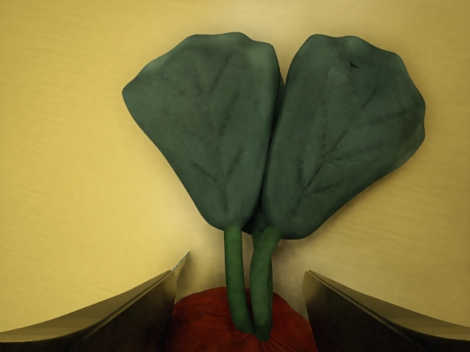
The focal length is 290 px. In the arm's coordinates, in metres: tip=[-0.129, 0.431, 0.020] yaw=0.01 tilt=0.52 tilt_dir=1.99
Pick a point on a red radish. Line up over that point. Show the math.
Red radish: pixel (228, 83)
Going straight down, the gripper lands at: (250, 253)
Offset right in the image ≈ -0.003 m
Offset up in the image ≈ 0.080 m
Image right, in the arm's axes = (cos(yaw), sin(yaw)) = (cos(0.01), sin(0.01)) = (1.000, 0.010)
Image up, in the arm's axes = (-sin(yaw), cos(yaw)) = (-0.010, 1.000)
Move = offset right * image right + offset up * image up = -0.003 * (1.000, 0.010) + 0.080 * (-0.010, 1.000) = (-0.004, 0.080) m
Target = tip + move = (-0.129, 0.431) + (-0.004, 0.080) = (-0.133, 0.511) m
Distance to move = sqrt((-0.004)^2 + 0.080^2) = 0.080 m
Lined up to begin with (within 0.02 m)? 0.080 >= 0.02, so no
